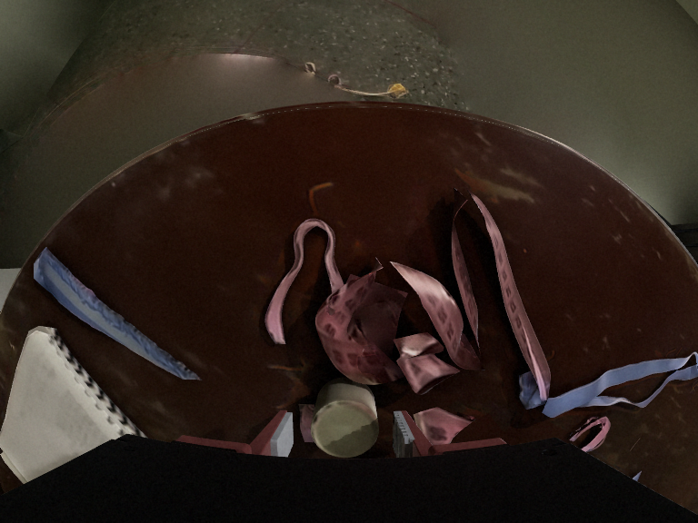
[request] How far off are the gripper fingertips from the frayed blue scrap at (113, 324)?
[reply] approximately 6.8 inches
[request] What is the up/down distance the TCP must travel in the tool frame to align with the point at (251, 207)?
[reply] up by 4.9 inches
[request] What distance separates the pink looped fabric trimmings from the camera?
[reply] approximately 8.0 inches
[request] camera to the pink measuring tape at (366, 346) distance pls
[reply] approximately 8.0 inches
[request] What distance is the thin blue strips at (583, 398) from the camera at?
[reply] approximately 7.9 inches
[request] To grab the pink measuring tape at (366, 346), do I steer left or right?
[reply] right
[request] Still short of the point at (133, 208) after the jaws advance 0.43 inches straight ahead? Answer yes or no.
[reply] yes
